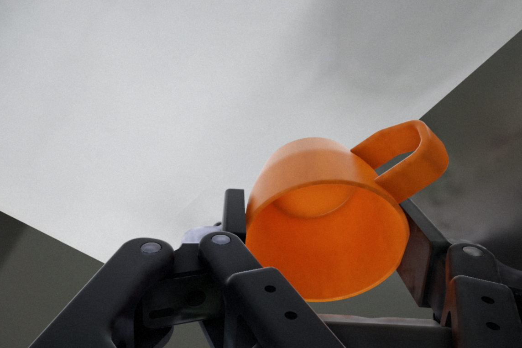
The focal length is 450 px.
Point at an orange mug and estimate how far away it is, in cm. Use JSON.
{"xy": [295, 224], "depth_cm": 18.8}
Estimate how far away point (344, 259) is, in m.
0.174
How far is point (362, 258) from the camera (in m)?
0.169
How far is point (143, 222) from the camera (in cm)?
32.5
